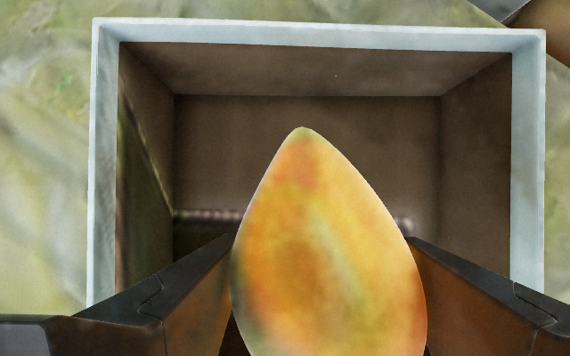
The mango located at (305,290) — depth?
about 7.3 centimeters
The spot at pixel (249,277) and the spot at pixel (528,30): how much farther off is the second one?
about 2.8 centimeters
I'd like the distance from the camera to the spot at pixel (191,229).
about 17.8 centimeters
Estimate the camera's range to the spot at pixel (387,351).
about 7.2 centimeters
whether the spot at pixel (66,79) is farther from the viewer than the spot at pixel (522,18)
no
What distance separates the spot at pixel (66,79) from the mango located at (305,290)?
about 18.2 centimeters
